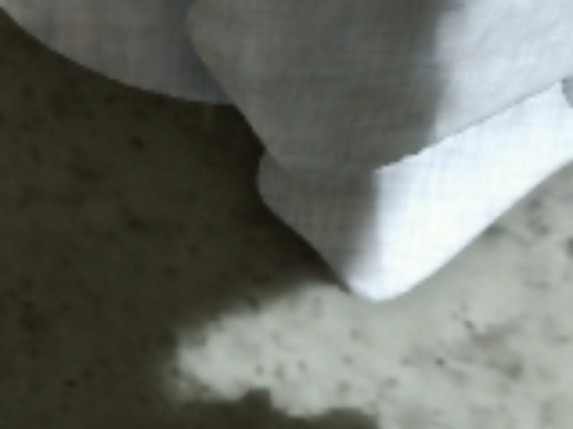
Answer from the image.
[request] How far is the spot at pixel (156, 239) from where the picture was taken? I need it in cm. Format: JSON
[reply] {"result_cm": 28.9}
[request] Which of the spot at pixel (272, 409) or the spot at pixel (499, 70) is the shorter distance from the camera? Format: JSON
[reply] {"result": "spot at pixel (499, 70)"}
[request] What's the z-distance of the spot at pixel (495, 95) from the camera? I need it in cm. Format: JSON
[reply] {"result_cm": 24.9}
